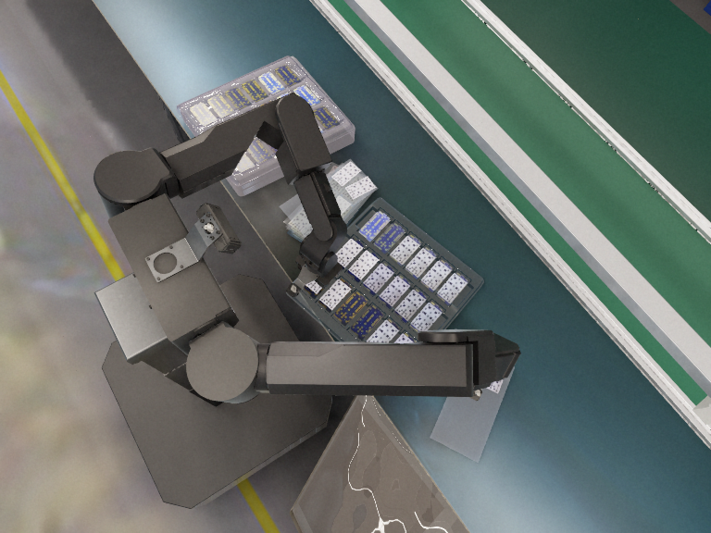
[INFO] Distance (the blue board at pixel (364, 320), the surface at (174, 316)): 0.57 meters.
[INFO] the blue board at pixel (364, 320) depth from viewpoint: 1.32 meters.
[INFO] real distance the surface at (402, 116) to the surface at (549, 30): 0.64 meters.
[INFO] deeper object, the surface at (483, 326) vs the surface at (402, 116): The surface at (402, 116).
